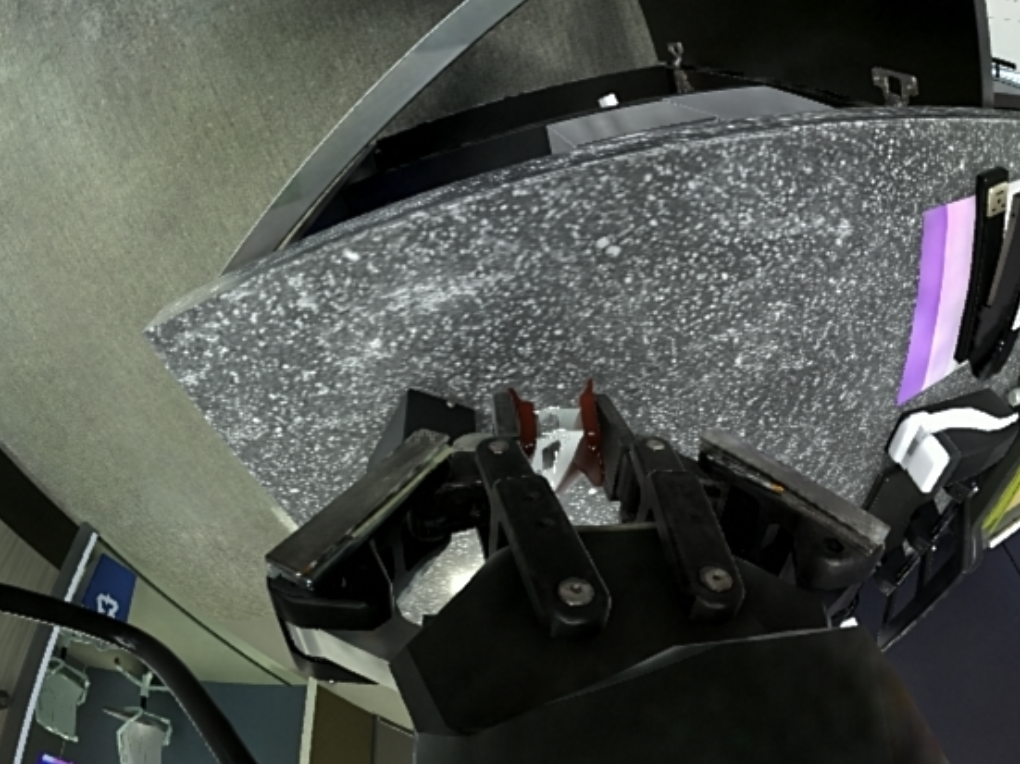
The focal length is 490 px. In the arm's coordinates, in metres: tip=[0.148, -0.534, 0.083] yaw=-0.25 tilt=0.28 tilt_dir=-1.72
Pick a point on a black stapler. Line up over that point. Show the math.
Black stapler: at (996, 326)
Where the gripper would land: (519, 303)
Offset right in the picture: about 0.360 m
Offset up in the picture: about 0.033 m (measured parallel to the ground, though from here the point appears below the landing spot)
Picture right, in the arm's axes = (cos(yaw), sin(yaw)) = (cos(-0.25), sin(-0.25)) = (0.969, -0.247)
Picture up, in the arm's axes = (-sin(yaw), cos(yaw)) = (0.247, 0.969)
Move = offset right * picture right + offset up * picture up = 0.360 * (0.969, -0.247) + 0.033 * (0.247, 0.969) = (0.357, -0.057) m
New position = tip + move = (0.148, -0.534) + (0.357, -0.057) = (0.505, -0.591) m
Distance to move = sqrt(0.357^2 + (-0.057)^2) = 0.362 m
Already lined up (within 0.02 m)? 0.362 >= 0.02, so no
